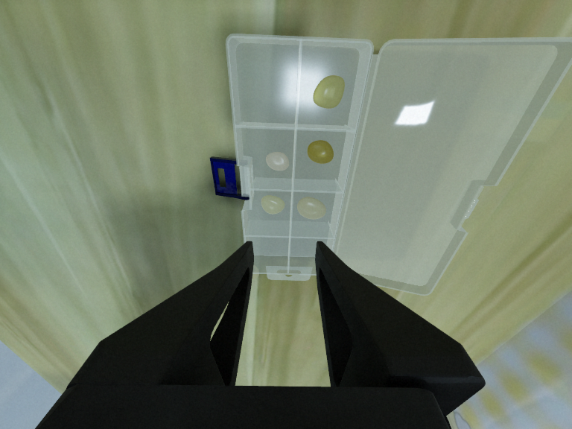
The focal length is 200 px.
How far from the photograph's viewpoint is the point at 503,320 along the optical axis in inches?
8.67

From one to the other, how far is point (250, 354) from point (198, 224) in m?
0.201

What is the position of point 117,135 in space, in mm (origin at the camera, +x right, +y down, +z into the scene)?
(-102, -48, 124)

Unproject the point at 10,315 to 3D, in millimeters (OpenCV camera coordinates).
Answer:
(-295, 108, 219)

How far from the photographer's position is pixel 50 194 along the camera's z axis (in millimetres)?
145

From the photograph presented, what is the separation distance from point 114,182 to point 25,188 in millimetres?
64

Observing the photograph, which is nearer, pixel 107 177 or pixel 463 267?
pixel 107 177

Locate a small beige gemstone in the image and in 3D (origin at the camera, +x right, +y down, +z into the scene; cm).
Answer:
(304, 206), at (1.2, -0.5, 13.8)

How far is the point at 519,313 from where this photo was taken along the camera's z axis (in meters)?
0.213

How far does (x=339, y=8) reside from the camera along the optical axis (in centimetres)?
9.5

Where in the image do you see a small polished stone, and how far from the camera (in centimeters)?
[317,152], 12.1 centimeters

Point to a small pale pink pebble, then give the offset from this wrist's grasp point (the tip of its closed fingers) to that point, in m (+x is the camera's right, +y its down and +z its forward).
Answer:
(279, 159), offset (-0.003, -0.054, 0.005)

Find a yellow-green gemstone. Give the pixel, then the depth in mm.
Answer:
[329,86], 103 mm

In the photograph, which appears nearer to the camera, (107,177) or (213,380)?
(213,380)

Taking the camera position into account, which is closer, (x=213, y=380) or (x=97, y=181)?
(x=213, y=380)

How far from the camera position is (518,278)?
0.187 m

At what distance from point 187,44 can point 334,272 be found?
0.419 ft

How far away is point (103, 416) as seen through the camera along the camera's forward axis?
3.5 cm

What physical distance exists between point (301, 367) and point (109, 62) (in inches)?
13.86

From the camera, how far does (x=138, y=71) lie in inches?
4.23

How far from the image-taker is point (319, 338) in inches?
9.46
